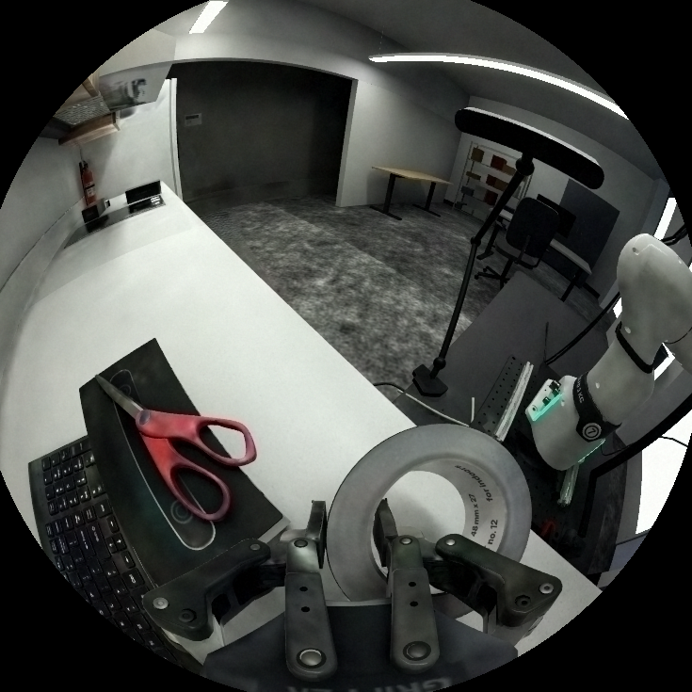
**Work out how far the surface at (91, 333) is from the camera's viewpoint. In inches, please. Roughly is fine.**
Around 10 in.

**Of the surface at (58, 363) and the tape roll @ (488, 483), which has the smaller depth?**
The tape roll @ (488, 483).

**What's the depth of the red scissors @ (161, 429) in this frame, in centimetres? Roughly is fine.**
Around 13 cm.

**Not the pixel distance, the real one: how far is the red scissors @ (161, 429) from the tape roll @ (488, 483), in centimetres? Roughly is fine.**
Around 21 cm.

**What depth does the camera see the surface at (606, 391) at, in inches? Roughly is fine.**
Around 9 in.

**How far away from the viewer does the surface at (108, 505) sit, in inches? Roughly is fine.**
Around 5 in.

